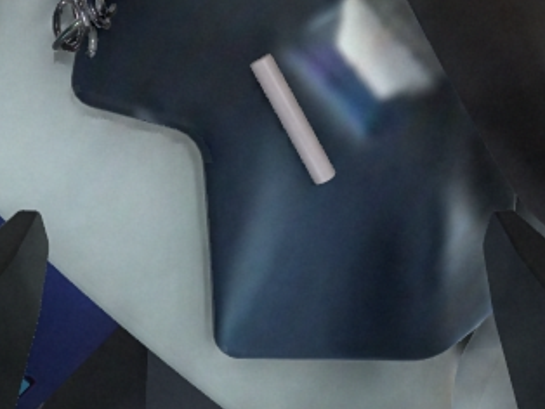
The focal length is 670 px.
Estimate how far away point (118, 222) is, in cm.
16.9
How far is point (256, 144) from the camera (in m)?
0.159
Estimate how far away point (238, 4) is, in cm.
15.7
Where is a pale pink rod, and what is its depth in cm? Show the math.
Pixel: (308, 137)
Edges: (259, 59), (326, 180)
Size in the image = √((326 − 259)² + (180 − 59)²) = 138 px
Actual size ≈ 3.2 cm
Distance from the camera = focal length × actual size / size in the image = 670 × 3.2 / 138 = 15.5 cm
